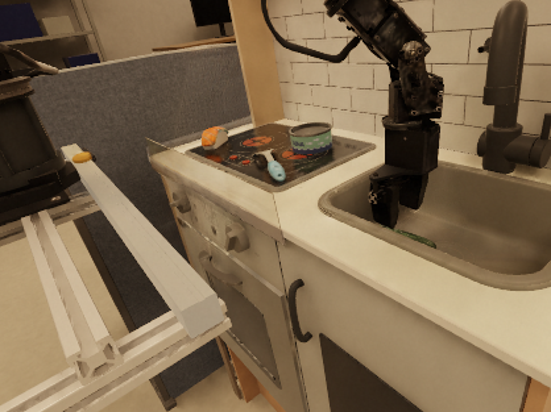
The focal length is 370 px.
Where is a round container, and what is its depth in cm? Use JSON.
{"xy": [311, 137], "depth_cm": 53.9}
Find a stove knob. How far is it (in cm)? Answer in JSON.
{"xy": [237, 232], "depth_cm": 47.2}
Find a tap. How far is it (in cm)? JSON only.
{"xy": [542, 142], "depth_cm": 38.3}
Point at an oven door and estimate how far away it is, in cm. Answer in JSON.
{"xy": [270, 331], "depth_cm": 54.5}
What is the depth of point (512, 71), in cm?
30.1
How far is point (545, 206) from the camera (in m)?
0.38
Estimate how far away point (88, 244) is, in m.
0.77
